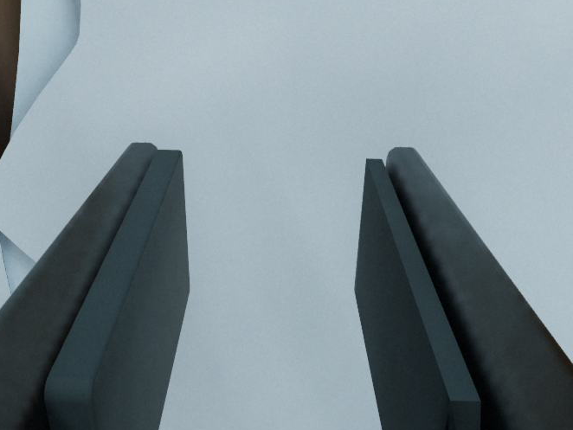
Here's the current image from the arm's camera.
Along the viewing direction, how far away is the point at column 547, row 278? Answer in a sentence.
The camera sees the point at column 547, row 278 at a depth of 6.5 in.

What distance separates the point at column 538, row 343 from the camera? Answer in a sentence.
The camera is separated from the point at column 538, row 343 by 1.7 in.

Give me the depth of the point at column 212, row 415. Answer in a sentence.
Along the camera's viewing axis, the point at column 212, row 415 is 6.3 in out.

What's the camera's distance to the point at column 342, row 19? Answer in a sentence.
Seen from the camera, the point at column 342, row 19 lies at a depth of 6.0 in.

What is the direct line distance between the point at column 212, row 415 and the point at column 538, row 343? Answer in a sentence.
Measured point to point, the point at column 212, row 415 and the point at column 538, row 343 are 5.1 in apart.

